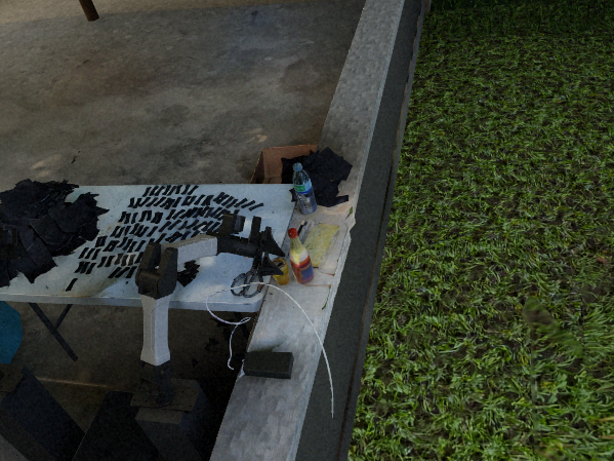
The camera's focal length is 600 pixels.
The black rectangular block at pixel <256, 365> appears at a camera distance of 1.69 metres.
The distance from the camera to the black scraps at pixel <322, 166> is 2.33 metres.
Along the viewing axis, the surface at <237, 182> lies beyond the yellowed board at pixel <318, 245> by 1.40 metres.
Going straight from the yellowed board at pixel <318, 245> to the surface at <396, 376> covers 0.79 metres.
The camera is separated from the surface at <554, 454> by 2.12 metres.
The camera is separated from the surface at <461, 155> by 3.48 metres.
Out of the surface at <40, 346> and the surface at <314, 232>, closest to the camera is the surface at <314, 232>.
